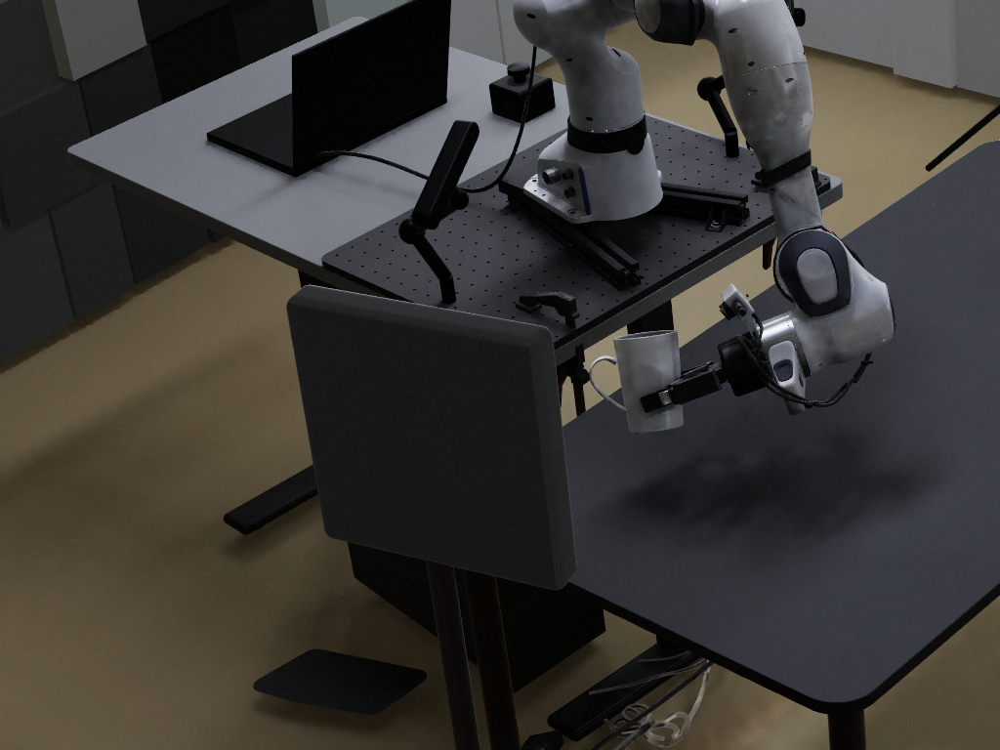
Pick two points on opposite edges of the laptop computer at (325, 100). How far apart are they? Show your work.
Actual span ~ 41.9 cm
Edge pixels: (227, 149), (449, 40)
Apparent span = sqrt((449 - 227)**2 + (149 - 40)**2) = 247 px
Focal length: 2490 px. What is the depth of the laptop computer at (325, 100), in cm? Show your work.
Depth = focal length * actual span / apparent span = 2490 * 41.9 / 247 = 422.4 cm
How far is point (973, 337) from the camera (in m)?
3.524
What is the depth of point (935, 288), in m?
3.650
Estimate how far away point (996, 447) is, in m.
3.286
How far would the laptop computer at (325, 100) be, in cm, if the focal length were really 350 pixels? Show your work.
Depth = focal length * actual span / apparent span = 350 * 41.9 / 247 = 59.4 cm
